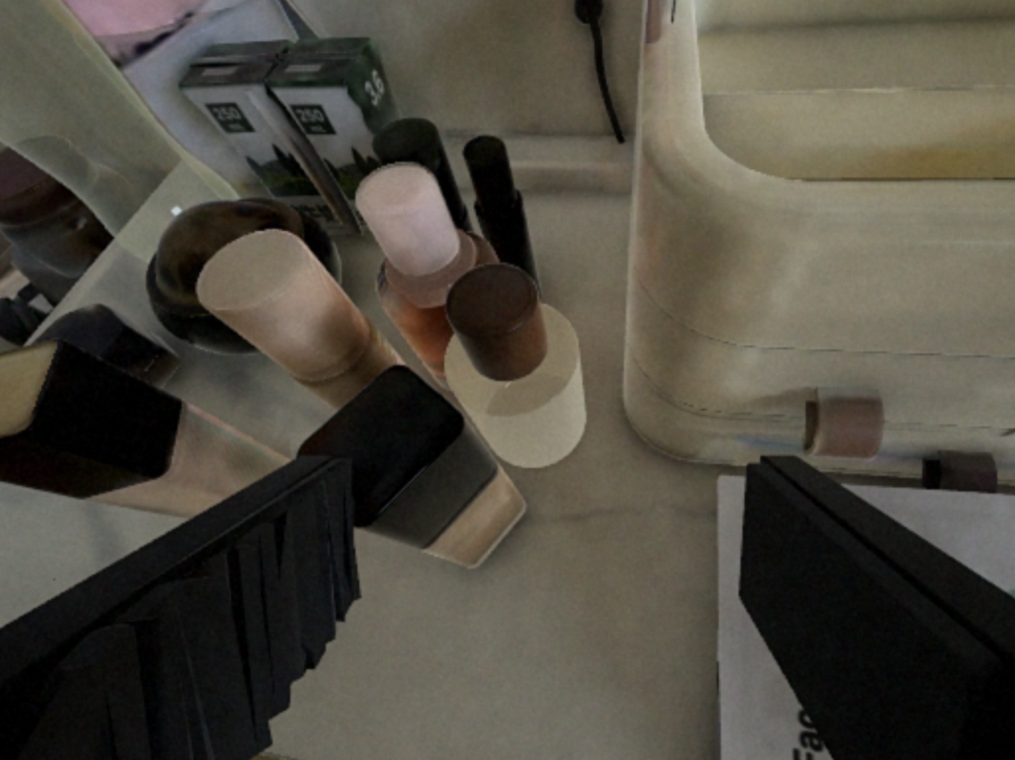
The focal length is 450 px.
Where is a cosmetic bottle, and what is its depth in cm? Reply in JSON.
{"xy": [542, 435], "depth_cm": 18.2}
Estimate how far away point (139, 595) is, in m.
0.04
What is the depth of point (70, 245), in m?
0.39
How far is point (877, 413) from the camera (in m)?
0.13
